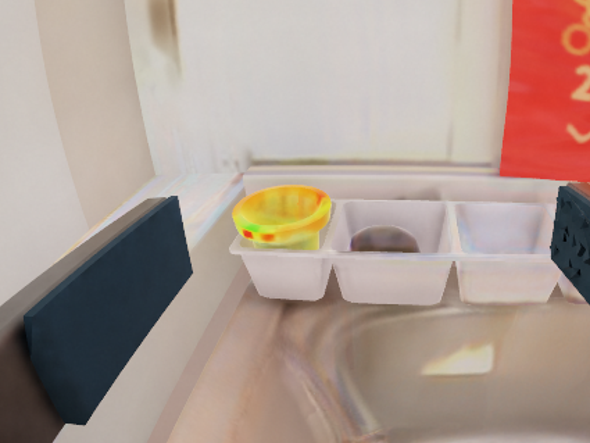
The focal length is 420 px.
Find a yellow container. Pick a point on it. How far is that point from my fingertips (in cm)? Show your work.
Where the fingertips would meet: pixel (367, 229), depth ~ 9.4 cm
Yellow container: pixel (290, 210), depth ~ 29.3 cm
Forward = object depth - fingertip depth = 29.3 - 9.4 = 19.9 cm
Right of the fingertips ~ -4.9 cm
Down from the fingertips ~ -0.9 cm
Straight-line distance = sqrt(forward**2 + right**2 + down**2) = sqrt(19.9**2 + (-4.9)**2 + (-0.9)**2) = 20.5 cm
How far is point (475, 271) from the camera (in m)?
0.246
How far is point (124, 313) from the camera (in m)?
0.066
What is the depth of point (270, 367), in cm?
25.1
